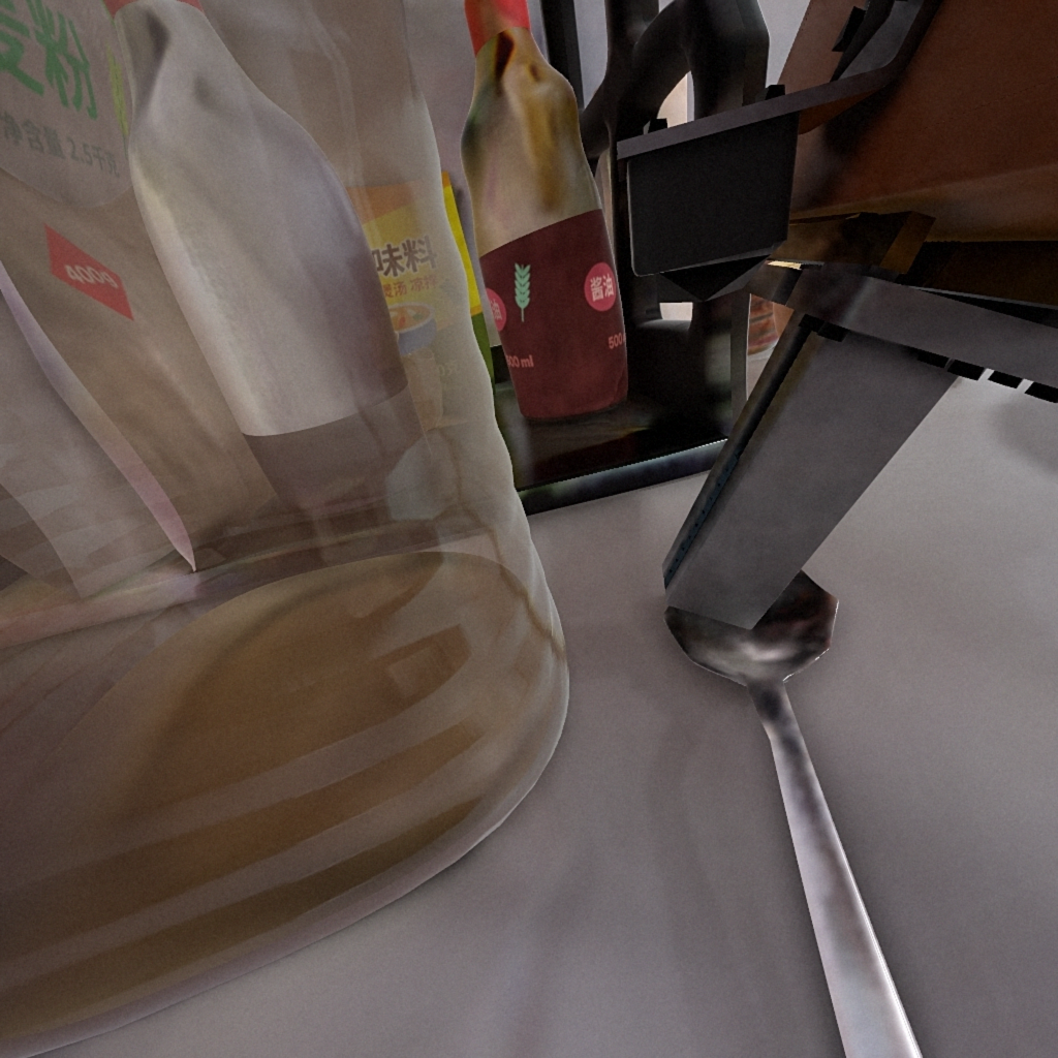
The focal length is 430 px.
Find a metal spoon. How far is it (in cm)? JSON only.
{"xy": [832, 884], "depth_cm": 6.7}
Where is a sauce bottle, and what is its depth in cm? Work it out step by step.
Pixel: (574, 339)
Endpoints: (474, 238), (603, 209)
Apparent size = sqrt((603 - 474)**2 + (238 - 209)**2) = 132 px
Real size ~ 7.2 cm
Distance = focal length * real size / apparent size = 430 * 7.2 / 132 = 23.5 cm
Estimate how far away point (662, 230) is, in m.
0.069
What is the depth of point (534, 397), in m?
0.273
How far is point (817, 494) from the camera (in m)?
0.090
